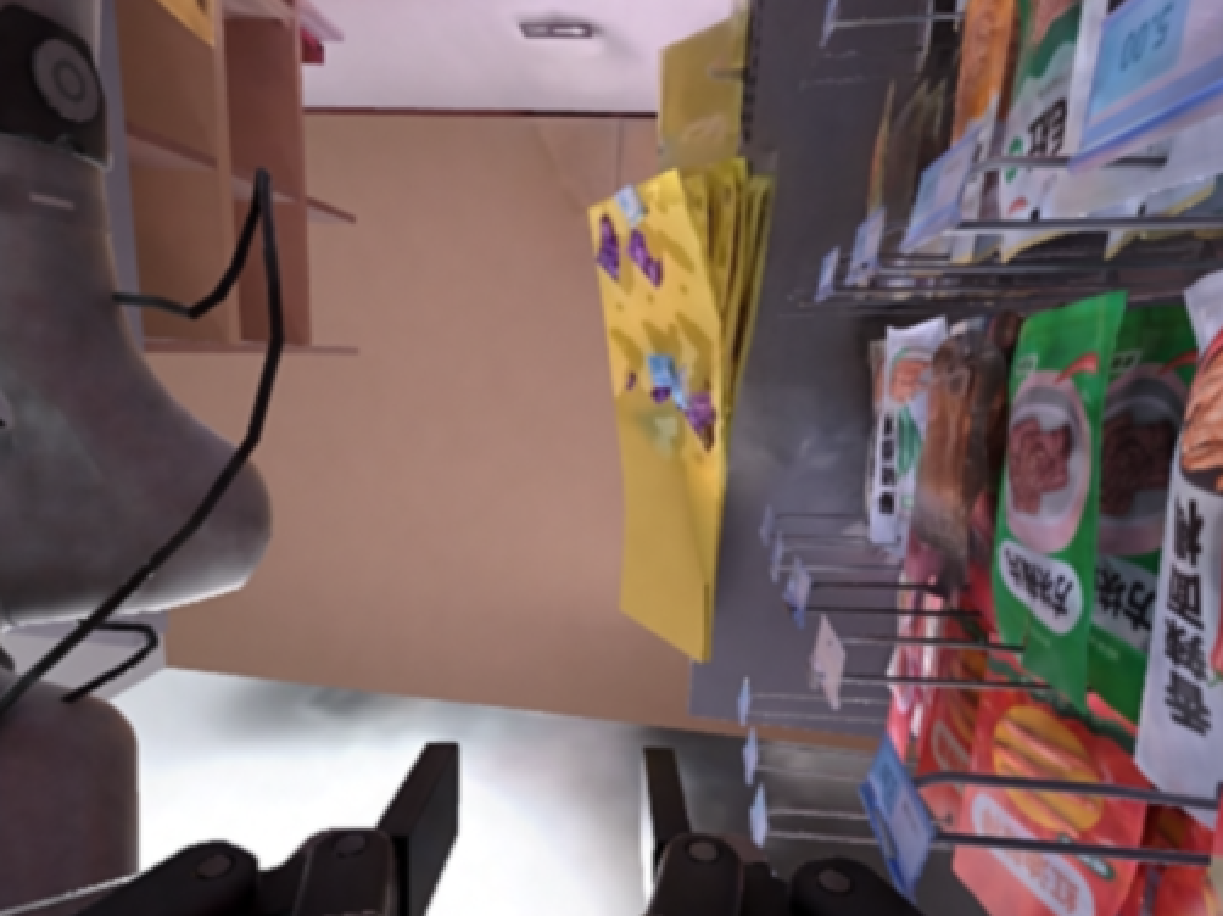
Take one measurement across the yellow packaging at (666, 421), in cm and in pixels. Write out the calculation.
Physical size ≈ 72.7 cm
Edges: (647, 180), (685, 652)
Apparent size = √((685 - 647)² + (652 - 180)²) = 474 px
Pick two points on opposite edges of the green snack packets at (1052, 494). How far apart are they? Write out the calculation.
Physical size ≈ 25.4 cm
Edges: (1034, 677), (1071, 305)
Apparent size = √((1071 - 1034)² + (677 - 305)²) = 374 px
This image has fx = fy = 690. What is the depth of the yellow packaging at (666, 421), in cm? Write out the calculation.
Depth = focal length × physical size / apparent size = 690 × 72.7 / 474 = 105.8 cm
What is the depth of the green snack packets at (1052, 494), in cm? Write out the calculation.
Depth = focal length × physical size / apparent size = 690 × 25.4 / 374 = 46.9 cm
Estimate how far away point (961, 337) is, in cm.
64.0
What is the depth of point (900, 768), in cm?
35.8
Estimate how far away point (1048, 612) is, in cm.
46.2
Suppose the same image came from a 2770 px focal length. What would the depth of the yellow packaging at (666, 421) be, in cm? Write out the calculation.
Depth = focal length × physical size / apparent size = 2770 × 72.7 / 474 = 424.9 cm
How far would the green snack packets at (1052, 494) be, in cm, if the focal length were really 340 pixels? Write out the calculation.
Depth = focal length × physical size / apparent size = 340 × 25.4 / 374 = 23.1 cm
